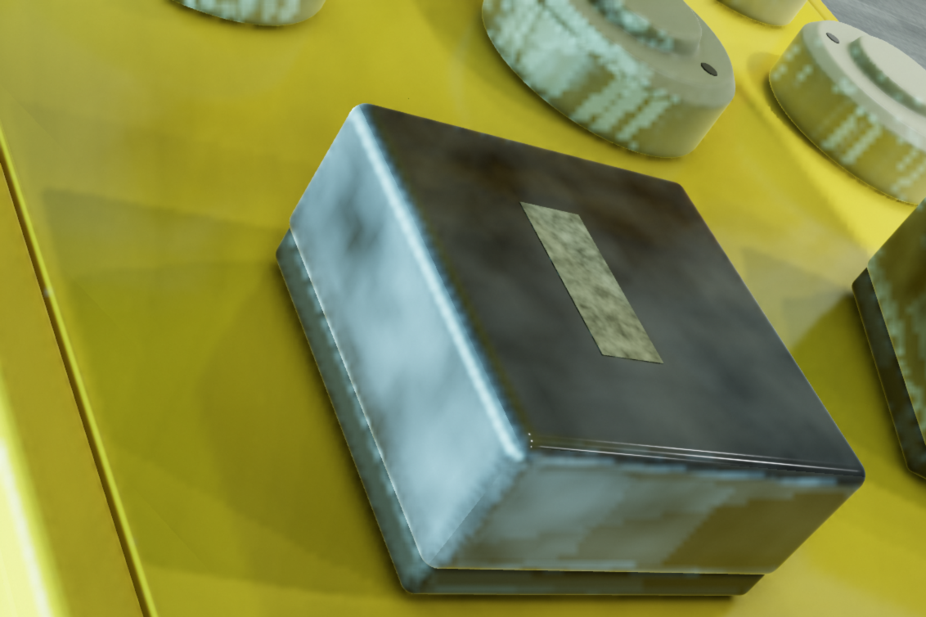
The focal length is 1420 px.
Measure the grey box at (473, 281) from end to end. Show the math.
Actual size ≈ 12.6 cm
Edge pixels: (359, 104), (677, 594)
Apparent size = √((677 − 359)² + (594 − 104)²) = 584 px
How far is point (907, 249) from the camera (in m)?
0.472
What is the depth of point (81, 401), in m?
0.269
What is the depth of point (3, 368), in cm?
26.3
